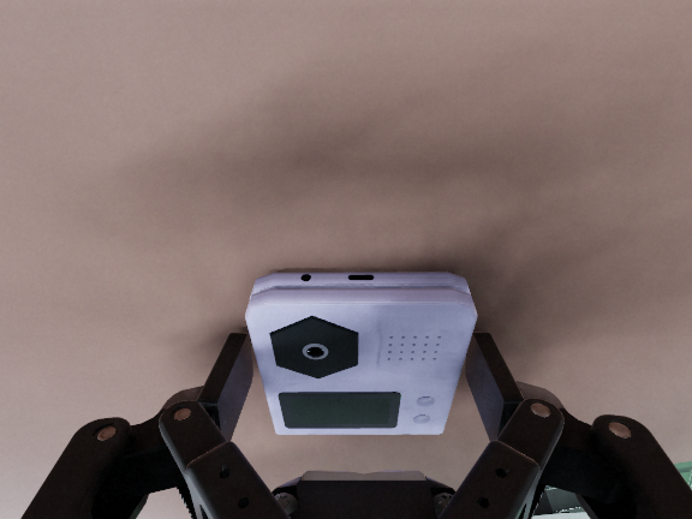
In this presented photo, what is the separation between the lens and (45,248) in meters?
0.129

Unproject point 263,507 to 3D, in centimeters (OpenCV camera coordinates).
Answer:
(-1.7, 5.1, 8.1)

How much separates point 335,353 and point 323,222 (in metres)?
0.045

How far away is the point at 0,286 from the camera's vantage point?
5.55 inches

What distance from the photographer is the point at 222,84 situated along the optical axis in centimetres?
9.6

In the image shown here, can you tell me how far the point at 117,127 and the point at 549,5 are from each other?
4.20 inches

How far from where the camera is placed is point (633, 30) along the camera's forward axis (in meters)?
0.087

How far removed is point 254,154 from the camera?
10.8cm

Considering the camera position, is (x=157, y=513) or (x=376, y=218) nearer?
(x=376, y=218)

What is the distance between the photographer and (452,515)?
79mm

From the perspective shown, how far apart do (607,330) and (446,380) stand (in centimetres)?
6.7

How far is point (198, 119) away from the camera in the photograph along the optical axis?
0.334 ft

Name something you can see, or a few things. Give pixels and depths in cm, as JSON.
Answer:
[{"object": "light purple gadget", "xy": [401, 346], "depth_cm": 13.4}]

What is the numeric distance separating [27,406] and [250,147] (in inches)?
7.23

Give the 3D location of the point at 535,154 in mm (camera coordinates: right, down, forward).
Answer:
(51, -29, 106)

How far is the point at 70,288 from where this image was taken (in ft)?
0.463

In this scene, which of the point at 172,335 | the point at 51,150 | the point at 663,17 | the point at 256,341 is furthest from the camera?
the point at 172,335

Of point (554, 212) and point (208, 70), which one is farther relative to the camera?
point (554, 212)
